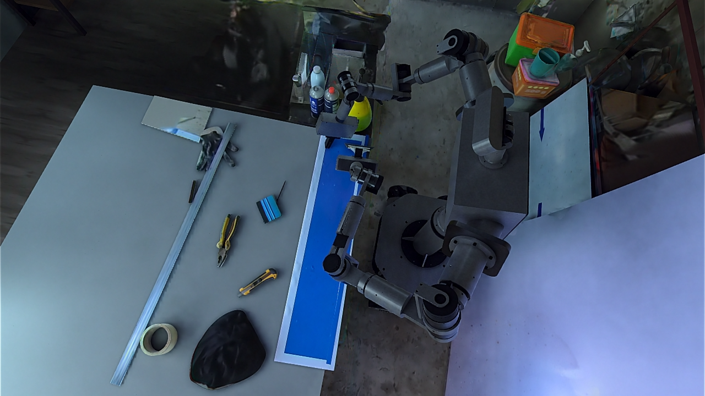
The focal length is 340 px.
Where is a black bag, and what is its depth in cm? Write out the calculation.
Location: (239, 351)
Edge pixels: (208, 328), (237, 382)
Apparent size = sqrt((237 - 208)**2 + (382 - 328)**2) = 61 px
True size ~ 19.8 cm
Depth = focal length * true size / apparent size = 340 * 19.8 / 61 = 110.4 cm
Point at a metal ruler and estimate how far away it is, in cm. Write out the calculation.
Location: (142, 322)
Edge pixels: (115, 384), (233, 123)
Apparent size = sqrt((233 - 115)**2 + (384 - 123)**2) = 286 px
True size ~ 99.4 cm
Depth = focal length * true size / apparent size = 340 * 99.4 / 286 = 118.2 cm
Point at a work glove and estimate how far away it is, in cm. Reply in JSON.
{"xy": [215, 133], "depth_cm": 139.1}
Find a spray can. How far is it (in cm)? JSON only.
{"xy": [318, 92], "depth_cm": 150.7}
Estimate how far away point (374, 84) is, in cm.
121.6
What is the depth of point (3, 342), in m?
1.107
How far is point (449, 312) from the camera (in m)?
0.700
